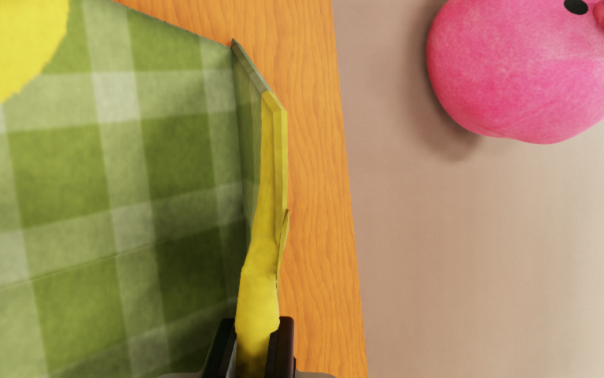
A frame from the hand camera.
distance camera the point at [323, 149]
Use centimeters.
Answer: 24.4 centimeters
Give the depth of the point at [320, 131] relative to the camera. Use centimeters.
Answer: 24.2 centimeters
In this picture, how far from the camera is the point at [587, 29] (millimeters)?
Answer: 426 millimeters
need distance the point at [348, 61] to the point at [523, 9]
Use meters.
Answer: 0.145 meters
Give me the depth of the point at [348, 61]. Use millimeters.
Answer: 414 millimeters
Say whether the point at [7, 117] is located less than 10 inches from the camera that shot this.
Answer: yes
